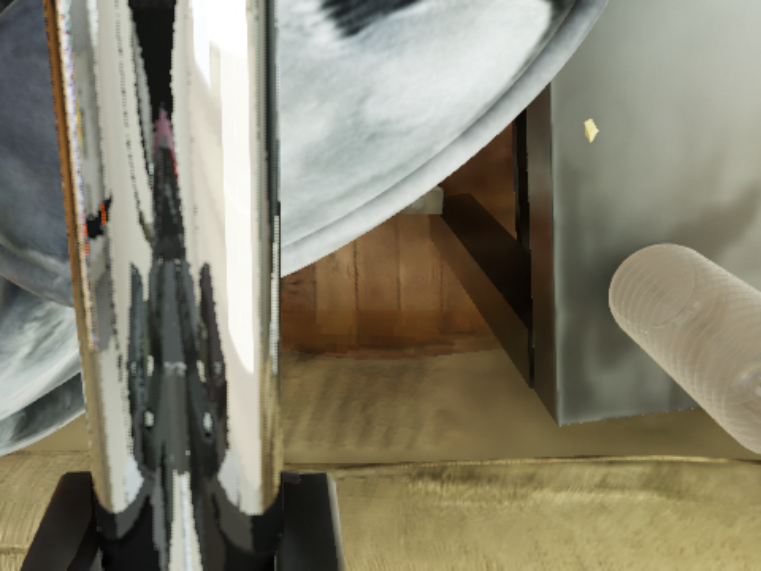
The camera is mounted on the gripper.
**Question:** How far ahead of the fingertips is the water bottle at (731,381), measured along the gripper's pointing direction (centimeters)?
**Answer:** 24.9 cm

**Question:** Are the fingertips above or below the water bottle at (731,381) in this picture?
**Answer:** below

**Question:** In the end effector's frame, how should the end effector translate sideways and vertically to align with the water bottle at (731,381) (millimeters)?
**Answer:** right: 220 mm; down: 106 mm

